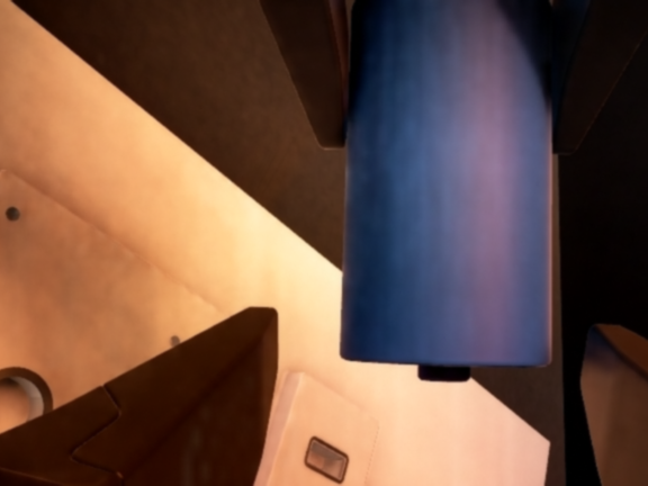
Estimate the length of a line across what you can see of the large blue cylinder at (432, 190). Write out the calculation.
Physical span ≈ 3.1 cm
Edge pixels: (345, 190), (551, 191)
Apparent span = √((551 − 345)² + (191 − 190)²) = 206 px
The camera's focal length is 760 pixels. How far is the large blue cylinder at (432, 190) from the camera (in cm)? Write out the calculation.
Distance = focal length × physical span / apparent span = 760 × 3.1 / 206 = 11.4 cm
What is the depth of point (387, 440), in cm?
32.6
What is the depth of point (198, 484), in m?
0.077
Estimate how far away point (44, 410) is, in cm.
20.2
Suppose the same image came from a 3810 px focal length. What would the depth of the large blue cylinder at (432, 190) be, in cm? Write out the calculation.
Distance = focal length × physical span / apparent span = 3810 × 3.1 / 206 = 57.3 cm
